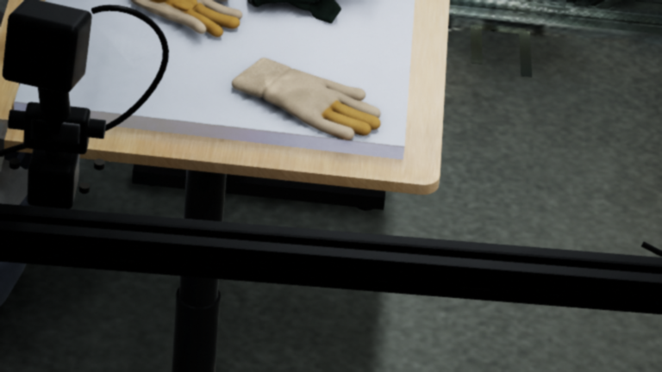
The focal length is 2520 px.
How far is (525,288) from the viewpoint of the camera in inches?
93.83

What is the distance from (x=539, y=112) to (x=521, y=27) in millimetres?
263

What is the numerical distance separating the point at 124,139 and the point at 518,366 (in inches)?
35.82

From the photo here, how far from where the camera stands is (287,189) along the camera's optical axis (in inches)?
160.05

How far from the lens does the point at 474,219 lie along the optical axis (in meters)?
4.11

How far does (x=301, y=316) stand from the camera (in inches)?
152.48

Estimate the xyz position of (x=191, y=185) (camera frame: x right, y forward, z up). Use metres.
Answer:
(-0.180, 3.251, 0.001)

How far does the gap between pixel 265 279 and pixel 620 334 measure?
163.5 cm

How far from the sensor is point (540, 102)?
14.409 ft

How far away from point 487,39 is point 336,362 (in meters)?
0.95

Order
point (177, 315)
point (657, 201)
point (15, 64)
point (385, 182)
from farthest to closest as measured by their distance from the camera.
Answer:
point (657, 201) → point (177, 315) → point (385, 182) → point (15, 64)

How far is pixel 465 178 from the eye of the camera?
4194 mm

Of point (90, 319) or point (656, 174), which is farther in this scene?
point (656, 174)

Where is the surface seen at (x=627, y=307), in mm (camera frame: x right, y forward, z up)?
(281, 2385, -116)

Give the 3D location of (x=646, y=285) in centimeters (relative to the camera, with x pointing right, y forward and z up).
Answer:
(29.6, 236.8, -9.4)

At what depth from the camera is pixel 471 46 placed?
4.51m

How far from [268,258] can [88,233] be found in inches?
6.66

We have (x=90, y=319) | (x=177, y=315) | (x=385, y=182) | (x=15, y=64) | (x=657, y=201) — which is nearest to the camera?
(x=15, y=64)

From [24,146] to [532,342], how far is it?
164.6 cm

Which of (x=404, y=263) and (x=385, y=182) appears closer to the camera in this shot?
(x=404, y=263)

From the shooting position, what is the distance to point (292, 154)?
3.19 meters

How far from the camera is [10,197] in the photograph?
3.57 metres

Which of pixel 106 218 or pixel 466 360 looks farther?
pixel 466 360
